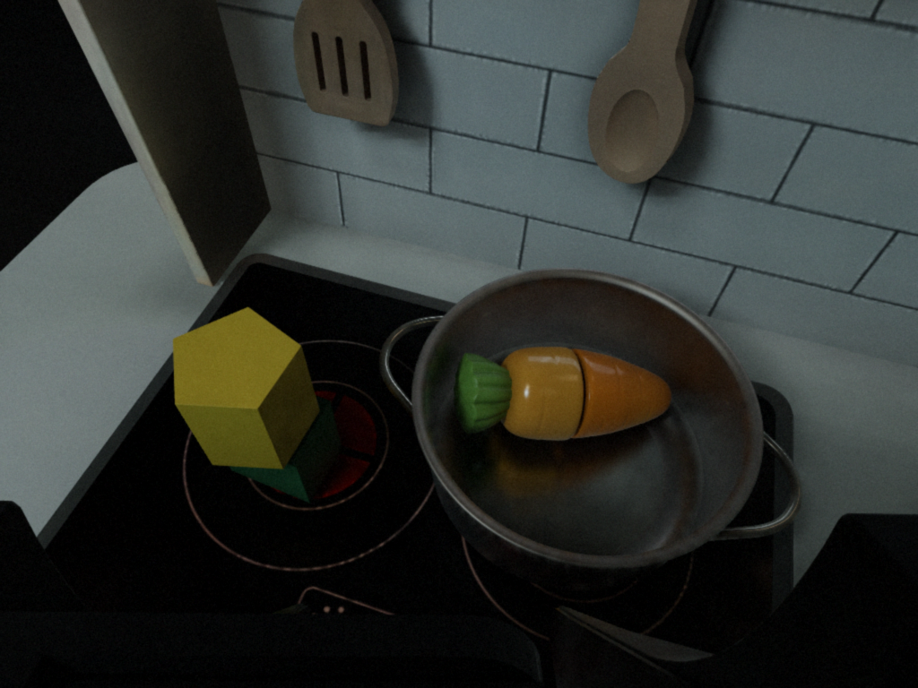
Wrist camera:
In the plane at right angles to the fingers, the tool must move to align with the toy carrot @ <604, 377> by 6.5 cm right and 0.5 cm up.
Centering the tool tip on the yellow block @ <235, 383> calls for a sideways translation of 6.0 cm left.
The lateral move that lines the hand up with the green block @ <295, 474> is 5.2 cm left.
The hand is nearer to either the spot at <178, 565> or the wooden spoon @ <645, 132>, and that one is the spot at <178, 565>.
Looking down the gripper's axis, the fingertips are behind the green block @ <295, 474> by 8.2 cm.
